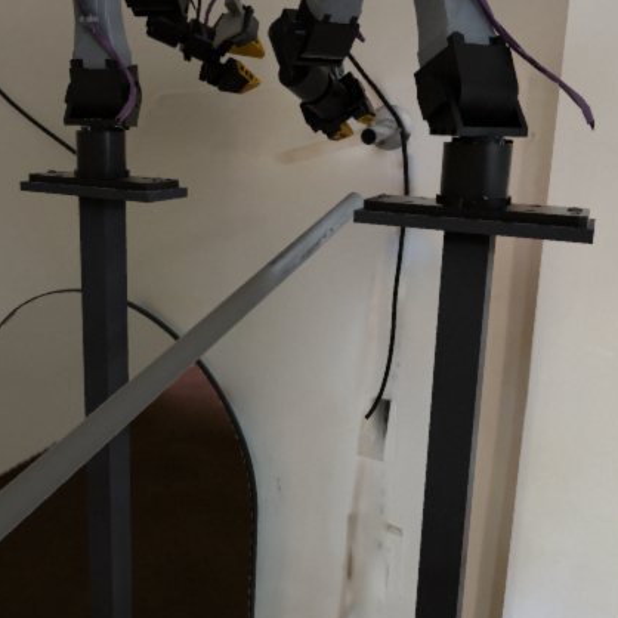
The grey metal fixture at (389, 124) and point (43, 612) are 1556 millimeters apart.
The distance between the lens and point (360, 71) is 1042 millimeters.
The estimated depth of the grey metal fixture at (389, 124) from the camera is 1031 millimeters.
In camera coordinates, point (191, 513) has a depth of 1437 millimeters.
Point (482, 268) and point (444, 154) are 113 millimeters apart.
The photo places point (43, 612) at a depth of 1738 millimeters.
